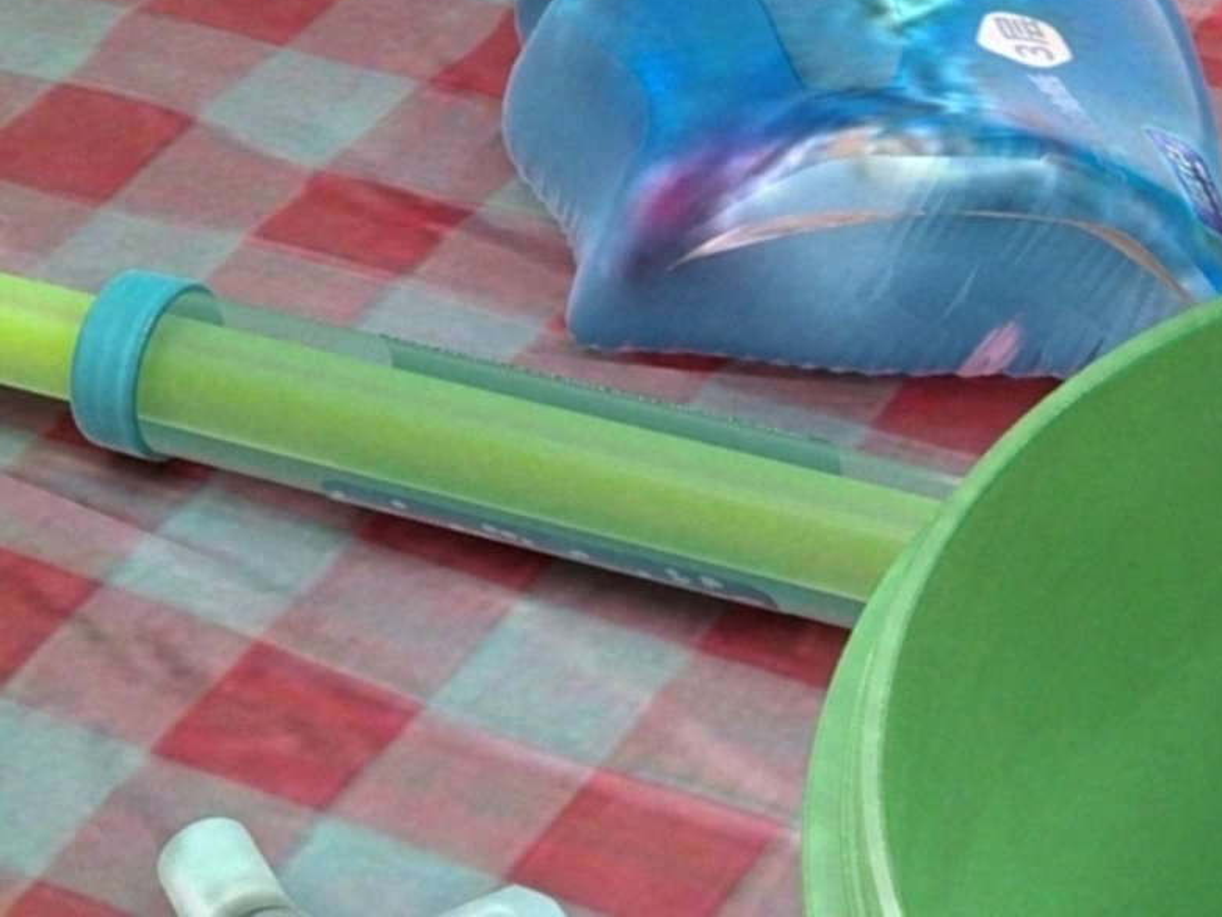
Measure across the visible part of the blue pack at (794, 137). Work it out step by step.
Real size ≈ 11.6 cm
Opposite edges: (546, 210), (1185, 23)
Size in the image = √((1185 - 546)² + (210 - 23)²) = 666 px
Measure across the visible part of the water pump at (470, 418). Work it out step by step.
Real size ≈ 2.7 cm
Opposite edges: (444, 526), (486, 358)
Size in the image = √((486 - 444)² + (526 - 358)²) = 173 px
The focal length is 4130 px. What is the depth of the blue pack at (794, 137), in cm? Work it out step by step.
Depth = focal length · real size / size in the image = 4130 · 11.6 / 666 = 71.9 cm
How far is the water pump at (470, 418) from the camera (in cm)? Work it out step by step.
Depth = focal length · real size / size in the image = 4130 · 2.7 / 173 = 64.5 cm
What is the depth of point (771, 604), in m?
0.624
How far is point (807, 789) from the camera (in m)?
0.387
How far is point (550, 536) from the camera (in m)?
0.633
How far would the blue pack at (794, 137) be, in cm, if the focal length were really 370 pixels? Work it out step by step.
Depth = focal length · real size / size in the image = 370 · 11.6 / 666 = 6.4 cm
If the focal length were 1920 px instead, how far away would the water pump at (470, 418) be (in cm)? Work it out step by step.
Depth = focal length · real size / size in the image = 1920 · 2.7 / 173 = 30.0 cm
